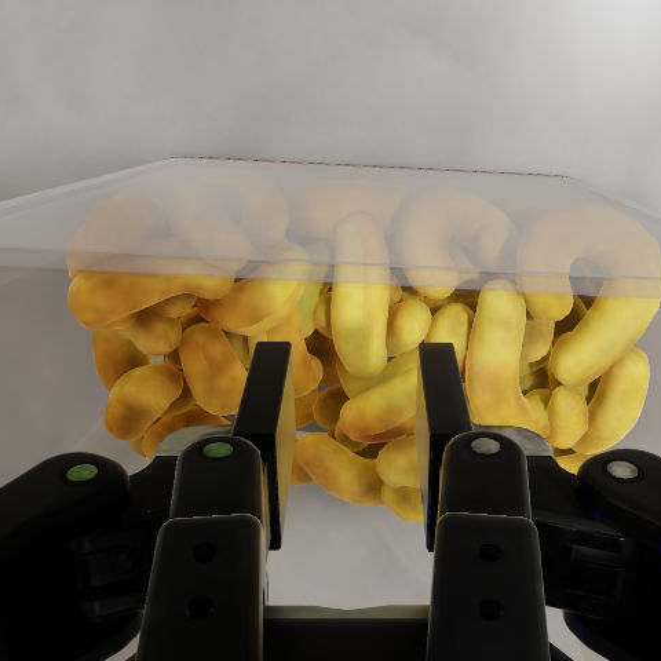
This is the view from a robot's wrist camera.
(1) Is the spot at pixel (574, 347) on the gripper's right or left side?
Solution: Right, as far as I can tell.
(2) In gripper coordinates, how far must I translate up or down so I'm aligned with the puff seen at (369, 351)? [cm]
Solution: The up/down offset of the puff seen at (369, 351) from the tool axis, in the gripper's own frame, is 1.4 cm down.
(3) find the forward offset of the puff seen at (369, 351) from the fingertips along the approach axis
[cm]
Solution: Around 4.7 cm forward.
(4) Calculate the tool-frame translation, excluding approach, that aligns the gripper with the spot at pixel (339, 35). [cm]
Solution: The sideways and vertical offset from the gripper's axis to the spot at pixel (339, 35) is 0.6 cm to the left and 5.7 cm up.
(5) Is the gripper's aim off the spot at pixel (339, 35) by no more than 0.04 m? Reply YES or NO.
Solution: NO
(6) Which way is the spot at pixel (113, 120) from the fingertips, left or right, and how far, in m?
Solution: For the spot at pixel (113, 120): 0.070 m to the left.
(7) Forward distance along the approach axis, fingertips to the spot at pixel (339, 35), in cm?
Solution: 9.7 cm more.
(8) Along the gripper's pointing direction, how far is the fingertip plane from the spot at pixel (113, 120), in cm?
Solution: It's 9.5 cm.
